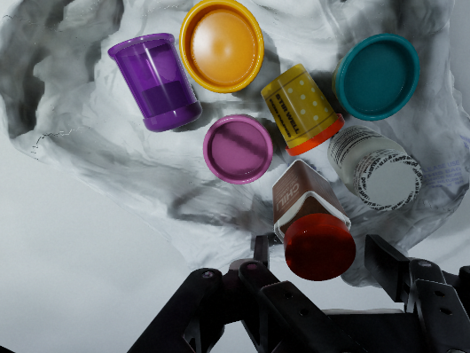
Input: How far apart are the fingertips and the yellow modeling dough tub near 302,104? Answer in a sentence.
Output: That's about 9.8 cm.
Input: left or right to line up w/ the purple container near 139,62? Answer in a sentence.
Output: Pretty sure it's left.
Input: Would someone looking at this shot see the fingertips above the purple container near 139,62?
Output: No.
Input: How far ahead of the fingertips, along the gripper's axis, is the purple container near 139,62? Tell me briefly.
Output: 2.2 cm forward.
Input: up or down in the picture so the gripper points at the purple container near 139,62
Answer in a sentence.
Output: Head up to aim at the purple container near 139,62.
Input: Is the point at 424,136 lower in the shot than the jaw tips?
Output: No.
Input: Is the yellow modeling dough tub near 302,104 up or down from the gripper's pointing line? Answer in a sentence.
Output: For pointing at the yellow modeling dough tub near 302,104, the required vertical shift in the end effector's frame is up.
